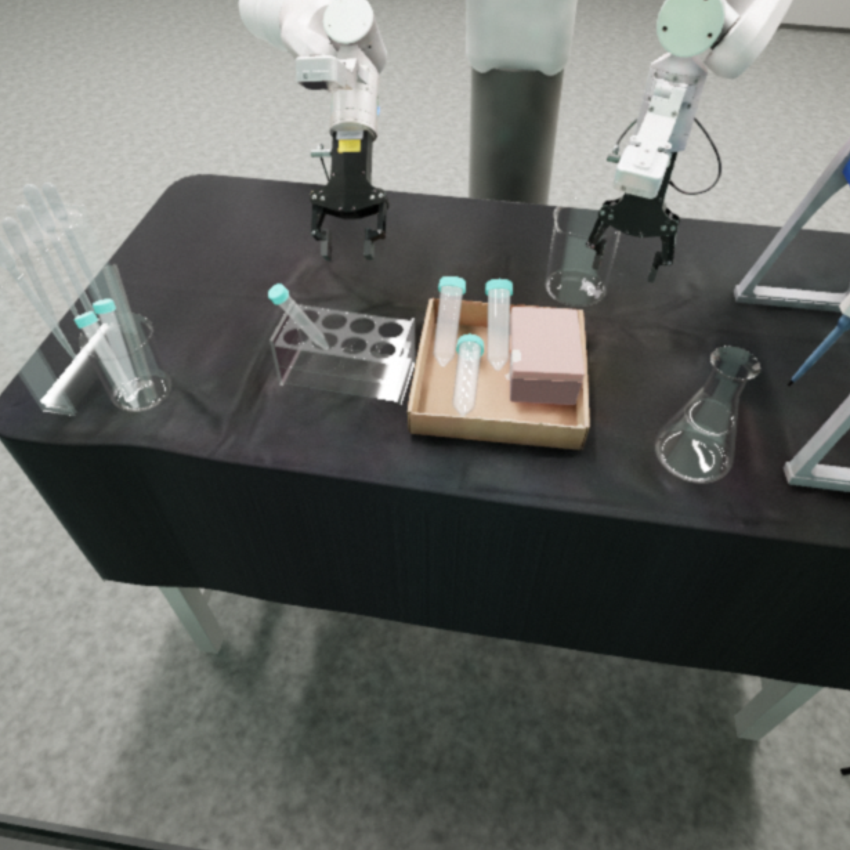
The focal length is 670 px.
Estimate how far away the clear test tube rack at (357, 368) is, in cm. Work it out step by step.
Actual size: about 17.1 cm
Edges: (270, 344), (414, 362)
Apparent size = sqrt((414 - 270)^2 + (362 - 344)^2) = 145 px
Depth = focal length * actual size / apparent size = 670 * 17.1 / 145 = 79.0 cm
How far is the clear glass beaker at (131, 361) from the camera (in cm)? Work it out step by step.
Actual size: about 7.2 cm
Edges: (99, 379), (158, 348)
Apparent size = sqrt((158 - 99)^2 + (379 - 348)^2) = 67 px
Depth = focal length * actual size / apparent size = 670 * 7.2 / 67 = 72.0 cm
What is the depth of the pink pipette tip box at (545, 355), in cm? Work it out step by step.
Actual size: about 8.4 cm
Edges: (510, 354), (581, 357)
Apparent size = sqrt((581 - 510)^2 + (357 - 354)^2) = 71 px
Depth = focal length * actual size / apparent size = 670 * 8.4 / 71 = 79.3 cm
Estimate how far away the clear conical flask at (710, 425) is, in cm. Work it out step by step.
Actual size: about 15.3 cm
Edges: (676, 476), (757, 358)
Apparent size = sqrt((757 - 676)^2 + (476 - 358)^2) = 143 px
Depth = focal length * actual size / apparent size = 670 * 15.3 / 143 = 71.7 cm
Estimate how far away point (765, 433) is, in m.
0.79
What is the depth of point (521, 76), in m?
1.16
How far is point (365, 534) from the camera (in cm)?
81.3
